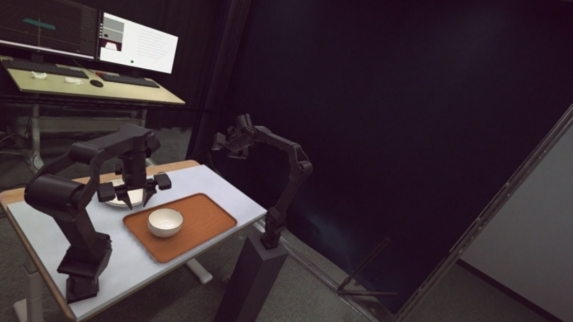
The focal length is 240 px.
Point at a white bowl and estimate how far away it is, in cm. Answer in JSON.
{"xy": [170, 225], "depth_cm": 92.2}
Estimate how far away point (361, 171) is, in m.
1.792
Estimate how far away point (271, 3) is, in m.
1.977
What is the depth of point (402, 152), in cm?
160.5
